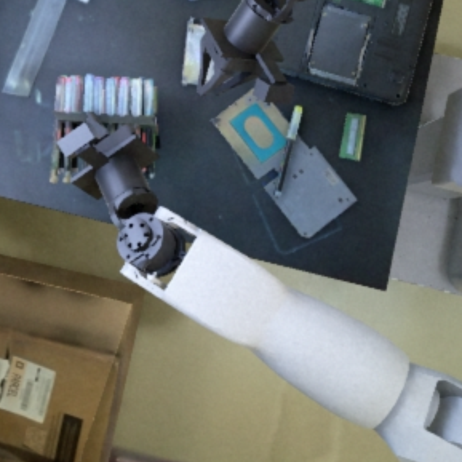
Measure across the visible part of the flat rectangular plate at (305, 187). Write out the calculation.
Physical span ≈ 10.4 cm
Edge pixels: (287, 164), (331, 220)
Span in pixels = √((331 − 287)² + (220 − 164)²) = 71 px
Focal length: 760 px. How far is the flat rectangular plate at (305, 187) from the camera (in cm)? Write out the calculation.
Depth = focal length × physical span ÷ span in pixels = 760 × 10.4 ÷ 71 = 111.3 cm
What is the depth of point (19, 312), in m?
1.458
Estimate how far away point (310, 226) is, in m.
1.132
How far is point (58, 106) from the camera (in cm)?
104.6
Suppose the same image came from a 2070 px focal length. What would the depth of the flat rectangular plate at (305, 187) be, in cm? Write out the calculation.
Depth = focal length × physical span ÷ span in pixels = 2070 × 10.4 ÷ 71 = 303.2 cm
